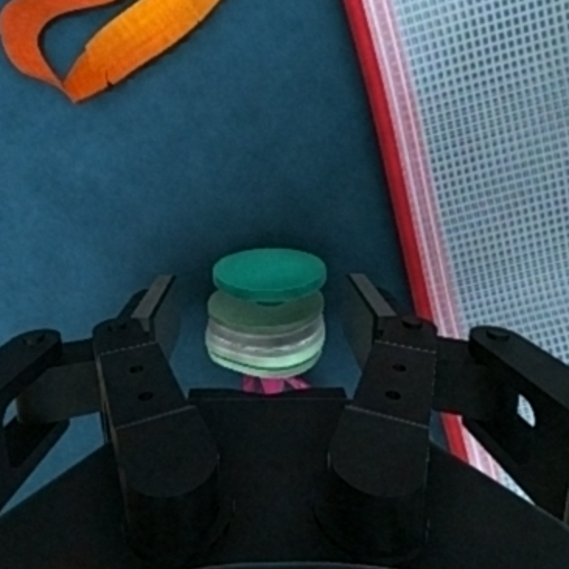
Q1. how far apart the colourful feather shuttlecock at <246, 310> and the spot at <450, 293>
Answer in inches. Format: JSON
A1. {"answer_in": 3.2}

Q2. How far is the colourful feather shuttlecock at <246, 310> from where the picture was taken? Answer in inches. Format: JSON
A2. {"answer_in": 5.5}

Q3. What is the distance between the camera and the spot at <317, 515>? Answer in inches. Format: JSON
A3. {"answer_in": 2.4}

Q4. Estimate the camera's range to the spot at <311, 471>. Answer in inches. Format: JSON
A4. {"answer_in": 2.7}

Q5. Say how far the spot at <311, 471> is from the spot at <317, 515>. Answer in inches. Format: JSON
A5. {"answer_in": 0.3}

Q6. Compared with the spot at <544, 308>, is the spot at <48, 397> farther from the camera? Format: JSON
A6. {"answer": false}

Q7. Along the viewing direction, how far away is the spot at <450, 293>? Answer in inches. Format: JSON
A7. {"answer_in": 6.7}

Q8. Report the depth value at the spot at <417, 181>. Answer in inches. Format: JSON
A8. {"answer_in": 6.0}

